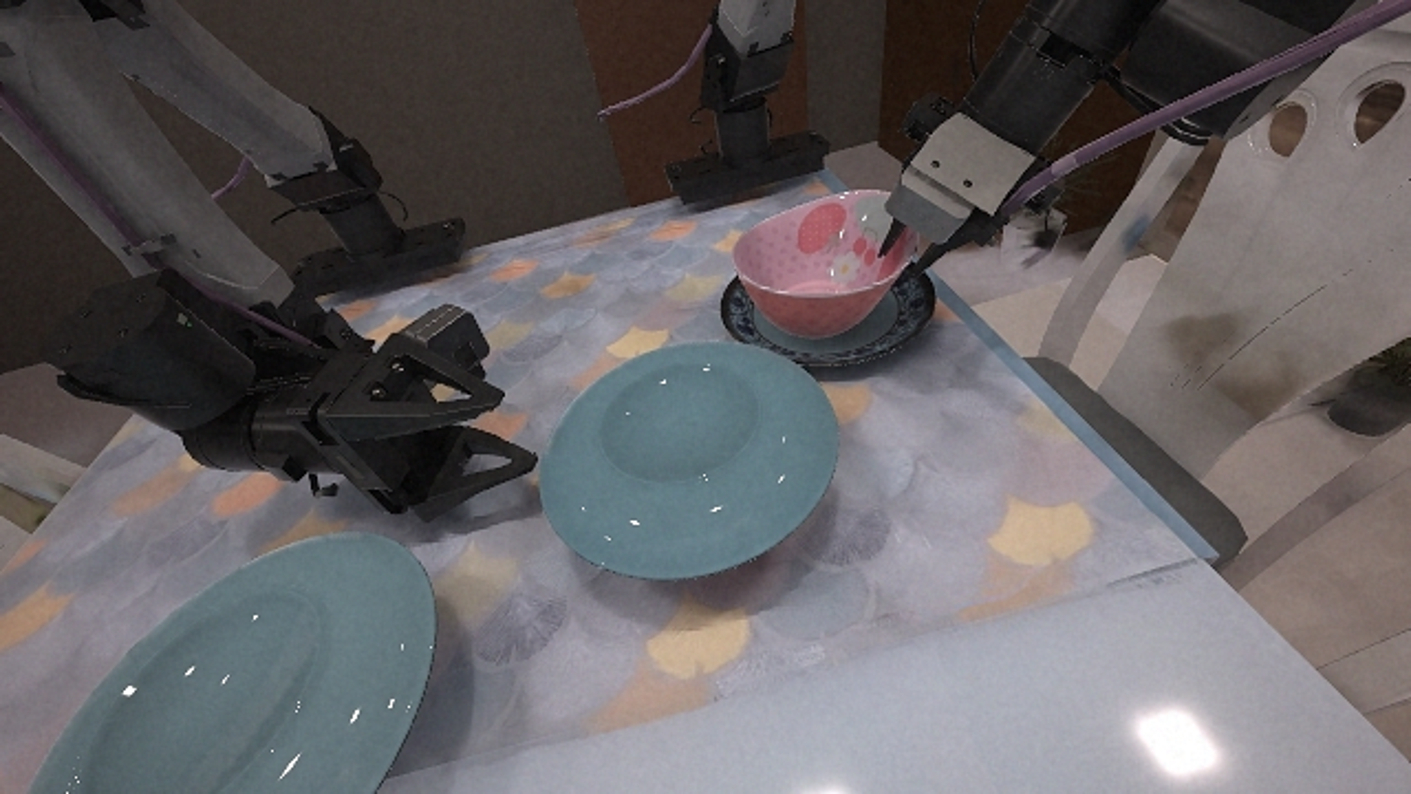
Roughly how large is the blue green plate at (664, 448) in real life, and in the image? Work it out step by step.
True size ≈ 17.2 cm
Opposite edges: (542, 509), (833, 412)
Size in the image = sqrt((833 - 542)^2 + (509 - 412)^2) = 307 px
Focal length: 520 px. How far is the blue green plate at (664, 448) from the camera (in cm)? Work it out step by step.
Depth = focal length * true size / size in the image = 520 * 17.2 / 307 = 29.1 cm
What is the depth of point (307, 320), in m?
0.373
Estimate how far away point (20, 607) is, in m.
0.373
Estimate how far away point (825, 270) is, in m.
0.469
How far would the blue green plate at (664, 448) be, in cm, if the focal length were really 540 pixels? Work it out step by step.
Depth = focal length * true size / size in the image = 540 * 17.2 / 307 = 30.3 cm
